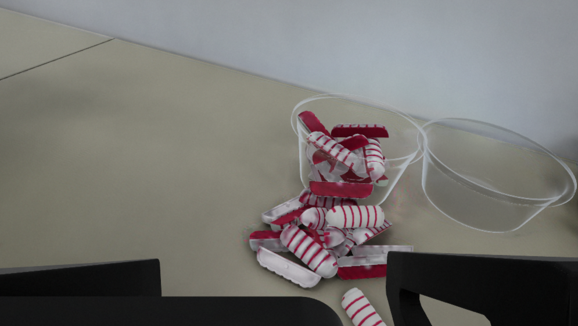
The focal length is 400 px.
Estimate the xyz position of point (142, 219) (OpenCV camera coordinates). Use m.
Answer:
(-0.123, 0.047, 0.333)

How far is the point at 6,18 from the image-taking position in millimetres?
670

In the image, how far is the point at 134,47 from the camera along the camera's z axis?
0.641 metres

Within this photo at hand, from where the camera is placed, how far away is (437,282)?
0.087 metres

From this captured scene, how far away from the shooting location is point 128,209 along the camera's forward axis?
13.42 inches

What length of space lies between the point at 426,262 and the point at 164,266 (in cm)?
24.6

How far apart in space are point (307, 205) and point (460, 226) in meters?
0.152

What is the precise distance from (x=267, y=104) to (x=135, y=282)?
44.5 centimetres

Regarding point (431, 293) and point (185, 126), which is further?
point (185, 126)

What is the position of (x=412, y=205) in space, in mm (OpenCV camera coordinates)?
(124, 42, 399)

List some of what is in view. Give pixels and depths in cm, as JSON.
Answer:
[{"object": "striped half-cylinder", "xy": [361, 320], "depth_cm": 27.3}, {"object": "clear plastic bowl", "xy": [479, 167], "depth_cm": 45.6}, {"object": "red-white half-cylinders", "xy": [349, 263], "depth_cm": 31.0}, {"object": "white half shell", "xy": [268, 261], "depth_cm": 30.6}]

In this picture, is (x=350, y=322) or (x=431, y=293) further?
(x=350, y=322)

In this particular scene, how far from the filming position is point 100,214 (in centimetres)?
33.1

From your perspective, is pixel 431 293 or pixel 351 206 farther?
pixel 351 206

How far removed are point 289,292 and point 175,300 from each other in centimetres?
25.7

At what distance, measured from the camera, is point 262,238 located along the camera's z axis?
317 mm

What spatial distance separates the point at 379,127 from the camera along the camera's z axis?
35.5cm

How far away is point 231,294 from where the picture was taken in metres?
0.285
